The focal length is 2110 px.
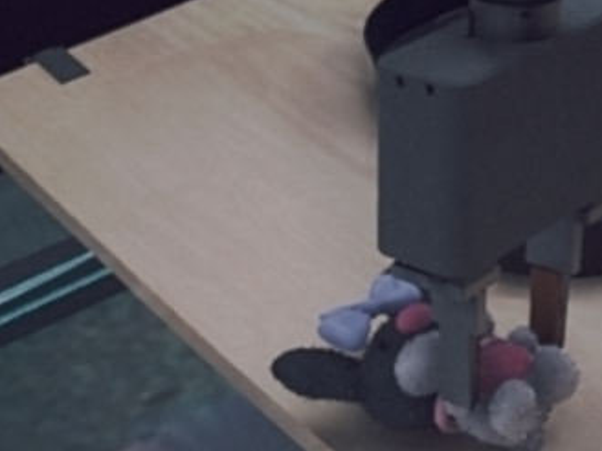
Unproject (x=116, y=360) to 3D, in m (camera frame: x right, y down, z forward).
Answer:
(-0.184, 0.135, 2.109)

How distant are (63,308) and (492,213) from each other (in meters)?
1.366

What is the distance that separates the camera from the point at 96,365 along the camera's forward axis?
6.909 ft

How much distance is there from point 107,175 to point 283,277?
155 mm

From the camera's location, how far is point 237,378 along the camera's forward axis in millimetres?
1021

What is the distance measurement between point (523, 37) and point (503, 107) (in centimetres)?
3.5

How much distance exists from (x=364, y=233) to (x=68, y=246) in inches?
44.00

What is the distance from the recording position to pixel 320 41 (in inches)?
50.49

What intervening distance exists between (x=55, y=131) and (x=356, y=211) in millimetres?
211

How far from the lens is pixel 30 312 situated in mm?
2149

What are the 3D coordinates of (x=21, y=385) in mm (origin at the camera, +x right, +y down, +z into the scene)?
(-277, 159, 2093)

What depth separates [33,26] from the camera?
233.4 cm

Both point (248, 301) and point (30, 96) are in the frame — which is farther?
point (30, 96)

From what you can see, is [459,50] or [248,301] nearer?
[459,50]

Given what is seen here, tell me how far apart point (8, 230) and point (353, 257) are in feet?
4.277

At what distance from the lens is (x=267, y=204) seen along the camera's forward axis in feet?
3.725

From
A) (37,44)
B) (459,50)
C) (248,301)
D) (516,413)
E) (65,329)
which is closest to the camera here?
(459,50)

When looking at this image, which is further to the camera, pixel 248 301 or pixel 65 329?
pixel 65 329

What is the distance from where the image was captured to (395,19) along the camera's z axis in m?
1.260

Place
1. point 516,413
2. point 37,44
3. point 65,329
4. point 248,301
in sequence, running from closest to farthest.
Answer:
point 516,413 → point 248,301 → point 65,329 → point 37,44

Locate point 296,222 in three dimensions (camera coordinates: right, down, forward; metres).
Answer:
(-0.002, -0.001, 1.117)

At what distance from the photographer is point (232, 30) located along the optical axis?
1.308 metres

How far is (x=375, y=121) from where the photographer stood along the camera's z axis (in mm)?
1194
